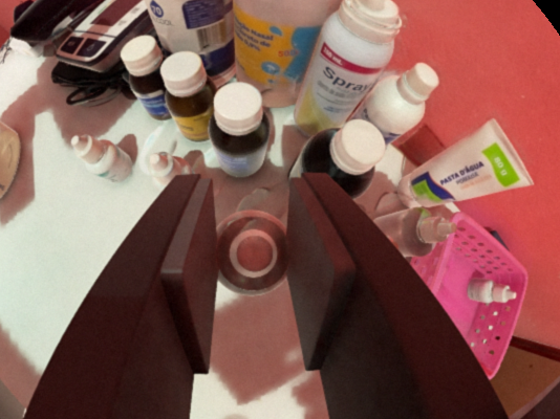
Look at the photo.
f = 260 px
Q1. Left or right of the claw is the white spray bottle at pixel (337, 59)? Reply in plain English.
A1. Pretty sure it's right.

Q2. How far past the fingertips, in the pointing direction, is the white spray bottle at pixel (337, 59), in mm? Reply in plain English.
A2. Roughly 89 millimetres.

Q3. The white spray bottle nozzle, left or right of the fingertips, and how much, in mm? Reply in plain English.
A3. Probably 61 millimetres to the right.

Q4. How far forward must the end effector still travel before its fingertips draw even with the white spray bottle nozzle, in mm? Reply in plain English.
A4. Close to 63 millimetres.

